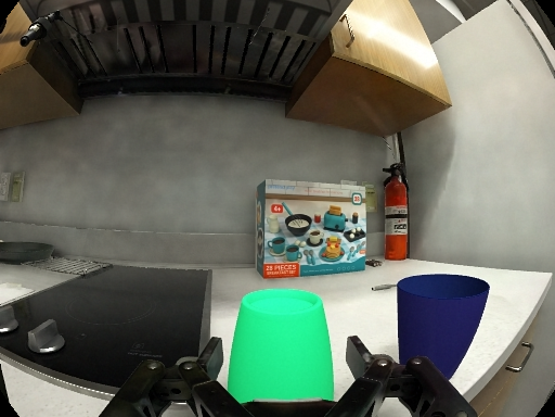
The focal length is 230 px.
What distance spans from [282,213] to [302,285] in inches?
6.88

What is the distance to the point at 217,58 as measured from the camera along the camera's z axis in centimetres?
50.9

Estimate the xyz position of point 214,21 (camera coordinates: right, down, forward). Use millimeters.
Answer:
(-141, -414, 373)

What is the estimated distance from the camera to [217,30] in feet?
1.33

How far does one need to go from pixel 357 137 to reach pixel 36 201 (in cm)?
125.0

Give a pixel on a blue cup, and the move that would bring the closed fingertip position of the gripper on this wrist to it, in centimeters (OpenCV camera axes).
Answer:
(442,323), offset (10.0, -2.5, -4.2)

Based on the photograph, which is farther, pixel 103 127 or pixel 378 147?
pixel 378 147

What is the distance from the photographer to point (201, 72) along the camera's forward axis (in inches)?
22.24

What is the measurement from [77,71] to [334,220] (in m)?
0.89

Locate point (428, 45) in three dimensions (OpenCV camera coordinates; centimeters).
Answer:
(54.4, -58.7, 54.3)

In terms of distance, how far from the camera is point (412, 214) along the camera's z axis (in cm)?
80.9

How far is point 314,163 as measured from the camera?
77.4cm

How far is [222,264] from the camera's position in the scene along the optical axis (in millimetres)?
648

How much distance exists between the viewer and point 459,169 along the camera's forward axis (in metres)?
0.59

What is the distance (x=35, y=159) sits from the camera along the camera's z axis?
48.5cm

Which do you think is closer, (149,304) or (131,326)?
(131,326)

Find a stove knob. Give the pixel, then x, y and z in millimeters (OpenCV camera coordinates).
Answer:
(50, 329), at (-211, 113, 114)

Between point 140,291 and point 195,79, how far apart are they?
1.926ft

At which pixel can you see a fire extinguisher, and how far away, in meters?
(392, 207), 0.741 meters

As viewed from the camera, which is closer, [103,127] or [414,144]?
[103,127]

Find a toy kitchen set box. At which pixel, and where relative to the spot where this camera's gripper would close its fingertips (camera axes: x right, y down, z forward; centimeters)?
[311,243], offset (8.0, -1.1, 40.8)
